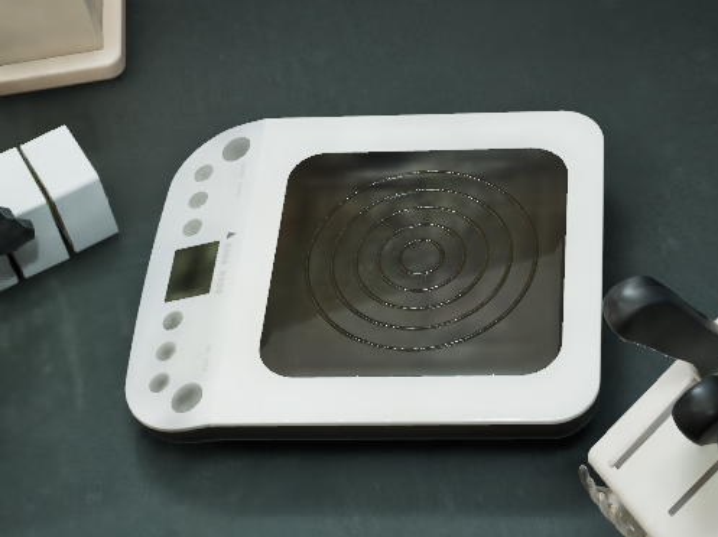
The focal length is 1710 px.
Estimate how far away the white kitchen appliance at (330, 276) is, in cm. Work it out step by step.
Actual size ≈ 18.1 cm
Endpoints: (145, 279), (602, 274)
Apparent size = sqrt((602 - 145)^2 + (279 - 274)^2) = 457 px
Distance from the camera = focal length * actual size / apparent size = 1710 * 18.1 / 457 = 67.7 cm
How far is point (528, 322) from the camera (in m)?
0.633
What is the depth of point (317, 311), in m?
0.647
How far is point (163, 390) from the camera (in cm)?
63.9
